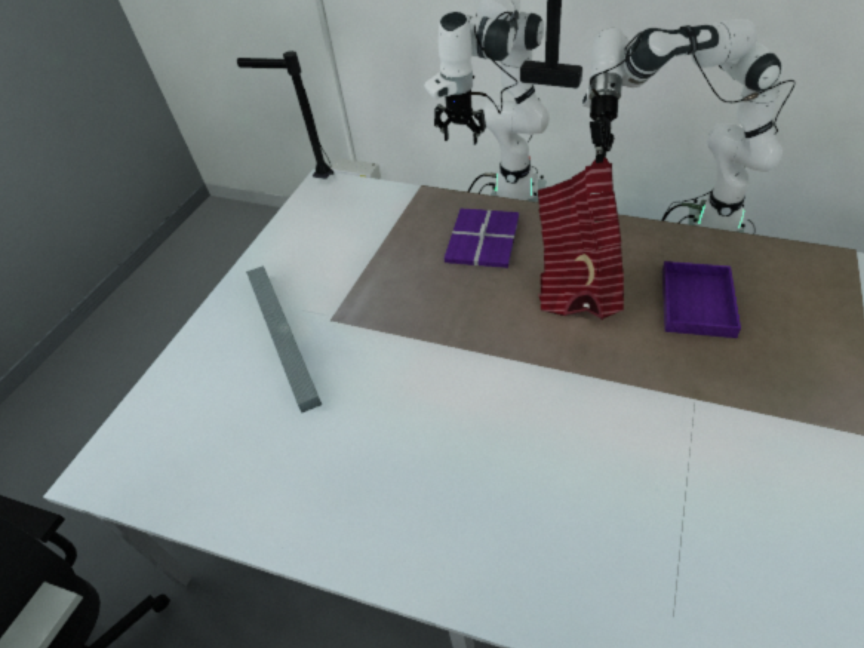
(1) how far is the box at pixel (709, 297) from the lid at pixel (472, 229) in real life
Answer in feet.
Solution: It comes to 2.8 ft.
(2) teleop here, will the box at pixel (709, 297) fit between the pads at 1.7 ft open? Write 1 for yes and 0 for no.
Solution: 1
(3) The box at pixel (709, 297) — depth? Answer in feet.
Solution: 6.2 ft or so.
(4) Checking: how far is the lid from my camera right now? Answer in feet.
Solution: I'd estimate 7.0 ft.
